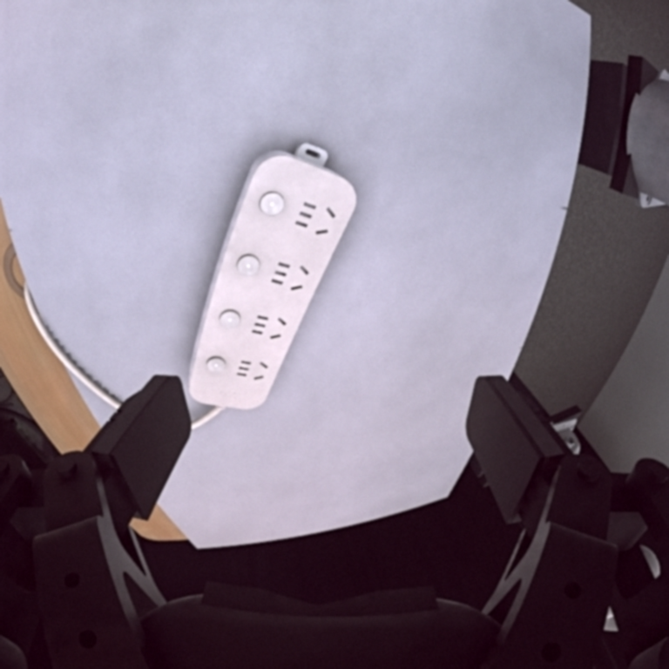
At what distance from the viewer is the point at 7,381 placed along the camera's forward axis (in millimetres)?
921

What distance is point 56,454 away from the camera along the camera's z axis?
106.9cm

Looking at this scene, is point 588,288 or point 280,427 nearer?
point 280,427

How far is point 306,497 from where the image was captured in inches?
18.55

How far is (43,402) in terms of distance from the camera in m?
0.276

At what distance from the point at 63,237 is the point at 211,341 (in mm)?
141

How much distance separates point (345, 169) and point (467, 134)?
0.338 feet

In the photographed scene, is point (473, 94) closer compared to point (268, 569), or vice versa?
point (473, 94)

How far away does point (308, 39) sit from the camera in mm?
155

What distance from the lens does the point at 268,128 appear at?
0.186m

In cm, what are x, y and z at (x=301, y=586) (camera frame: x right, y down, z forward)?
(-16.4, 126.6, 136.5)

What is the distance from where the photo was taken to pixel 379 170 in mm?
221

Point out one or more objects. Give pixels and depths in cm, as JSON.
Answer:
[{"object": "white power strip", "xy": [275, 241], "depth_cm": 20.2}, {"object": "white power cord", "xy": [91, 384], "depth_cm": 25.5}]

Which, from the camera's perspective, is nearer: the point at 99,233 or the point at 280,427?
the point at 99,233

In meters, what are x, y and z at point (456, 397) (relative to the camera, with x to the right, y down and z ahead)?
(0.156, 0.081, 0.410)

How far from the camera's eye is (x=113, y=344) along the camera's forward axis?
9.71 inches

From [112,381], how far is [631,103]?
24.05 inches

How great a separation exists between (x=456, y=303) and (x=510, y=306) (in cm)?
7.8
